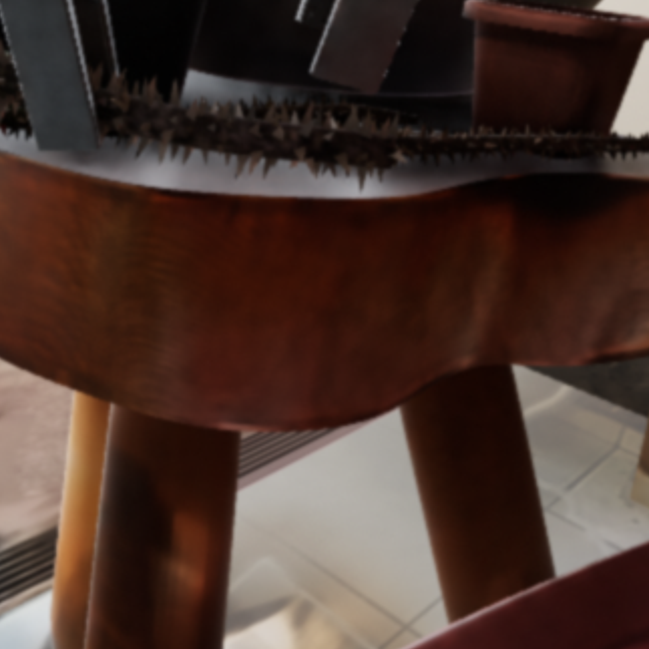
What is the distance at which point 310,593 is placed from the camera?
1.394m

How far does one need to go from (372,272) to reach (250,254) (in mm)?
73

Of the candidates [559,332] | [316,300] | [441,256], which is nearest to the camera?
[316,300]

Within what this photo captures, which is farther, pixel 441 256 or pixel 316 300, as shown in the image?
pixel 441 256

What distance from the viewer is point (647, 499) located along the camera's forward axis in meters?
1.707

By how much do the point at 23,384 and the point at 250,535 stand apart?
26.50 inches

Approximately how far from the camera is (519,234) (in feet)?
1.947

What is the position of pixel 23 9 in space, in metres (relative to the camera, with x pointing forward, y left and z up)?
(0.302, 0.109, 0.114)

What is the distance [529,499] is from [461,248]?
1.265 ft

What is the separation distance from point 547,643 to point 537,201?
0.867 feet

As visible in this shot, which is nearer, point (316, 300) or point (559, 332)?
point (316, 300)

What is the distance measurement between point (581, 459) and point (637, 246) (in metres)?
1.276

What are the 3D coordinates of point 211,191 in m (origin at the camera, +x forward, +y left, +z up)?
(0.467, 0.060, 0.071)

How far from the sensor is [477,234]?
560 millimetres

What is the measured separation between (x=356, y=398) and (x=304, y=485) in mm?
1135

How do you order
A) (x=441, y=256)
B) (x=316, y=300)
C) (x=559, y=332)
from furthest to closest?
(x=559, y=332), (x=441, y=256), (x=316, y=300)

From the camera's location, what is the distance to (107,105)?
340 millimetres

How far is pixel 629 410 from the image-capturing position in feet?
6.728

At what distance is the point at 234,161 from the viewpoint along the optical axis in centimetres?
53.1

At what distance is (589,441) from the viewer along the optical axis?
1909mm

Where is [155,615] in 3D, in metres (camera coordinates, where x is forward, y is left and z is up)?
(0.690, 0.128, -0.215)

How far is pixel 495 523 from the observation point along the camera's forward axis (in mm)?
850
